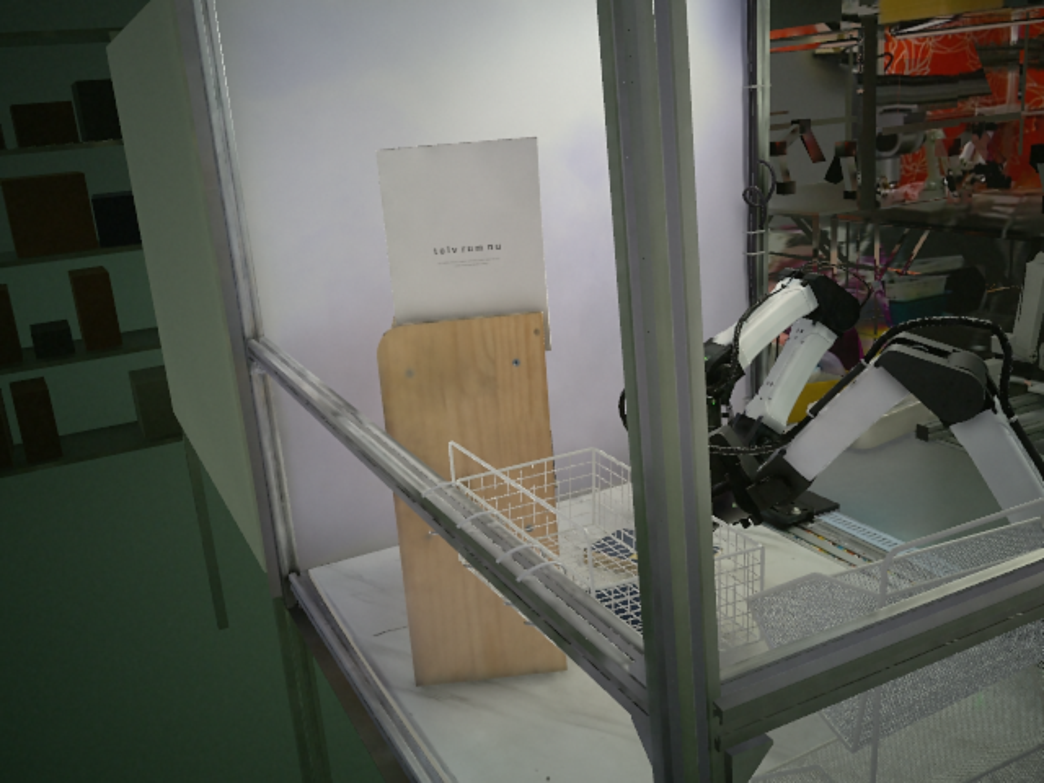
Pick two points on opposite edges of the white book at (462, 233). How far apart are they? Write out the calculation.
Actual size ≈ 19.8 cm
Edge pixels: (456, 143), (468, 316)
Size in the image = √((468 − 456)² + (316 − 143)²) = 173 px
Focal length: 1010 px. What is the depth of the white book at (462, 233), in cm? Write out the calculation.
Depth = focal length × actual size ÷ size in the image = 1010 × 19.8 ÷ 173 = 115.6 cm
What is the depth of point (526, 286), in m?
1.18
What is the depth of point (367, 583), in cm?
160.0
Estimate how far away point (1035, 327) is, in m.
1.96
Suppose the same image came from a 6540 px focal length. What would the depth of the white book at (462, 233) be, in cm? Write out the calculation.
Depth = focal length × actual size ÷ size in the image = 6540 × 19.8 ÷ 173 = 748.5 cm
